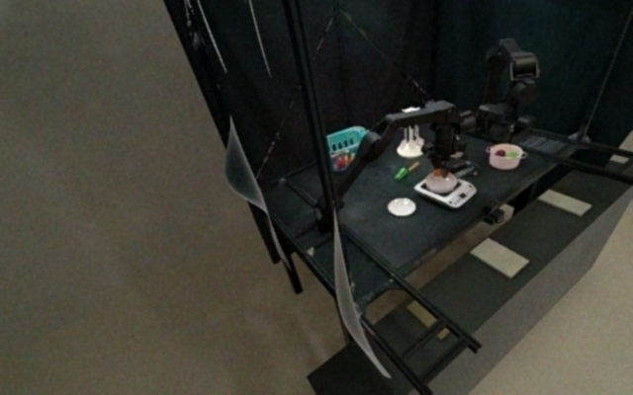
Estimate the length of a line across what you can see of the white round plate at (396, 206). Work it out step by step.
Real span ≈ 10.0 cm
Opposite edges: (387, 206), (415, 206)
Span in pixels = 415 - 387 = 28 px
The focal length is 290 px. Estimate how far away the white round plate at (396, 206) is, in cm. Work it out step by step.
Distance from the camera = focal length × real span / span in pixels = 290 × 10.0 / 28 = 103.6 cm
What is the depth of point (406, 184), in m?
1.214
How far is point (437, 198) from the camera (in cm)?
105.8
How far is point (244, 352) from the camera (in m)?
1.561
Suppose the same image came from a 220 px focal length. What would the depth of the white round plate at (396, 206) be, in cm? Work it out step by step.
Distance from the camera = focal length × real span / span in pixels = 220 × 10.0 / 28 = 78.6 cm
